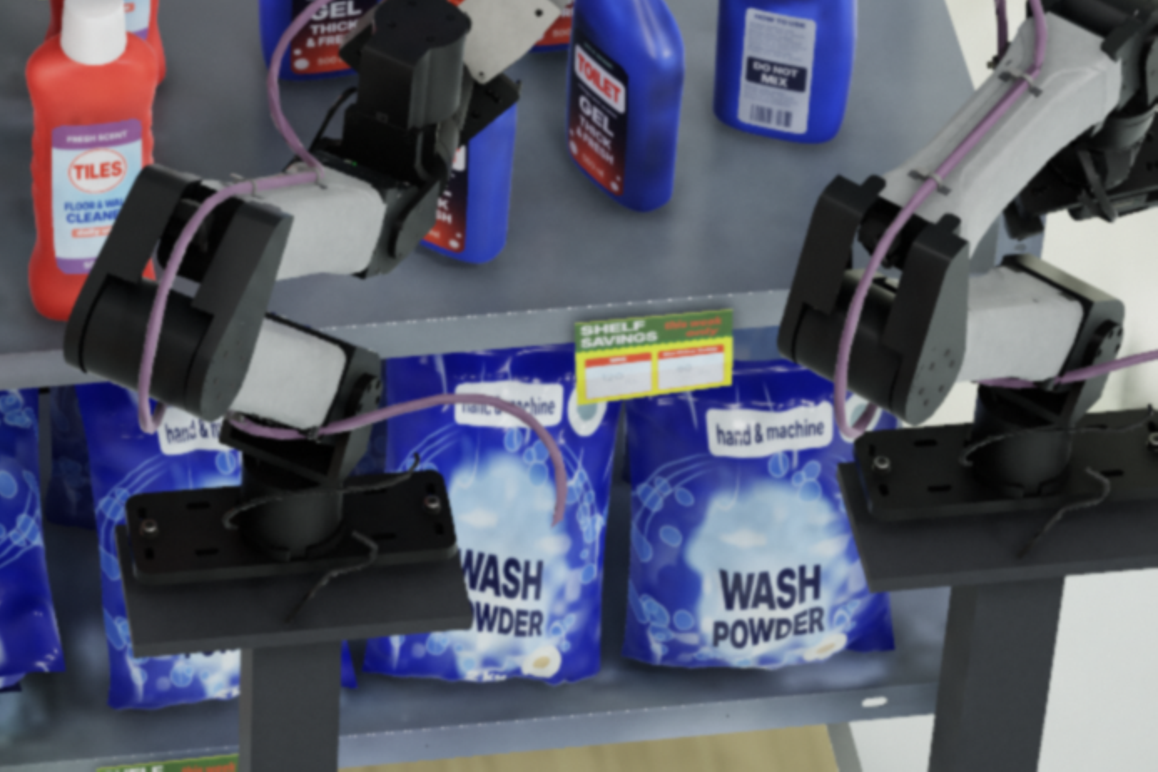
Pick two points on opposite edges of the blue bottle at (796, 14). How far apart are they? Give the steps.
True span: about 9.2 cm
Opposite edges: (718, 8), (857, 20)
Apparent span = sqrt((857 - 718)^2 + (20 - 8)^2) = 140 px
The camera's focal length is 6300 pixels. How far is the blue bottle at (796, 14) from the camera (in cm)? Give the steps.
Distance = focal length * true span / apparent span = 6300 * 9.2 / 140 = 414.0 cm
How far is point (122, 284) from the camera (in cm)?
358.2
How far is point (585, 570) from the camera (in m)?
4.31
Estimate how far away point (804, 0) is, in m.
4.13
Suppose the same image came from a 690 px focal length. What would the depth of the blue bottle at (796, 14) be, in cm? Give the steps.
Distance = focal length * true span / apparent span = 690 * 9.2 / 140 = 45.3 cm
